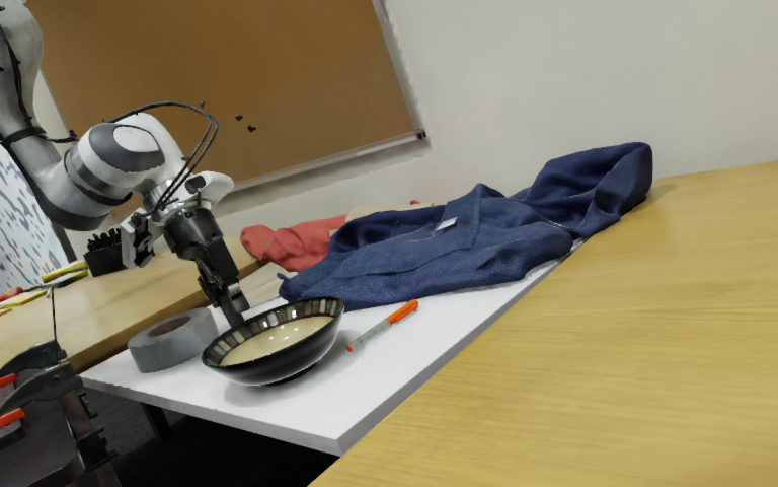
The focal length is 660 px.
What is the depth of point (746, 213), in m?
0.891
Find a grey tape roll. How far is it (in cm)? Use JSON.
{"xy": [175, 342], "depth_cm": 107.3}
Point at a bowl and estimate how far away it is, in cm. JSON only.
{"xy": [268, 345], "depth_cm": 96.3}
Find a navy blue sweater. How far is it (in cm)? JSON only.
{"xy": [490, 239], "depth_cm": 100.3}
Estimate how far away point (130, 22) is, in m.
2.076
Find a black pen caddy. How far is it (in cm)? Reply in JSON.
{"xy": [110, 258], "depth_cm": 214.2}
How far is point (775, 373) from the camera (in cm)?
52.9
